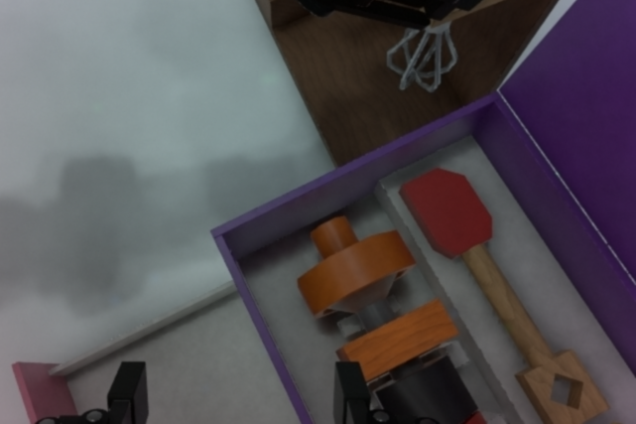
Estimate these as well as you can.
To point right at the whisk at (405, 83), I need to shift 86 mm to the right and 76 mm up.
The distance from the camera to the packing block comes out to 220 mm.
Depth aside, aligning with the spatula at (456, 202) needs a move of 96 mm to the right and 26 mm up.
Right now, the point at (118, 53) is 313 mm from the gripper tips.
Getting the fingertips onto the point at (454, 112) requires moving 91 mm to the right, 67 mm up and 106 mm forward.
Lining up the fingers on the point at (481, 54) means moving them 133 mm to the right and 92 mm up.
